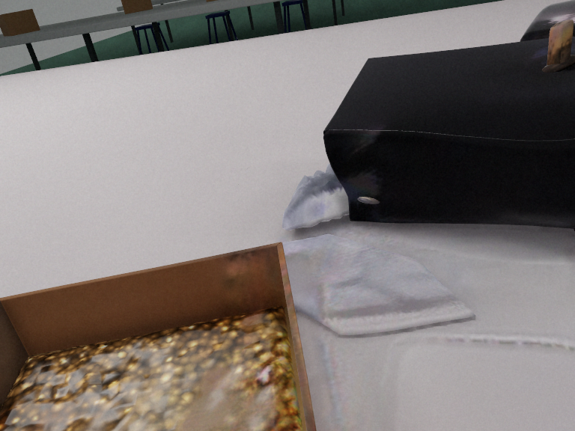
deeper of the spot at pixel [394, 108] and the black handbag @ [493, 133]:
The spot at pixel [394, 108].
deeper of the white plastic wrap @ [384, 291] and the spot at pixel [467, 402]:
The white plastic wrap @ [384, 291].
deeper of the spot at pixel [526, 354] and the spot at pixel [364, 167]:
The spot at pixel [364, 167].
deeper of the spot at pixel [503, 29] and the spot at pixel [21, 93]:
The spot at pixel [21, 93].
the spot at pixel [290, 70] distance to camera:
836 millimetres.
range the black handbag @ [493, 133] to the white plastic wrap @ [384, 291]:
100 millimetres.
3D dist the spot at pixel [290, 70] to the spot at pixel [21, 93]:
692 millimetres.
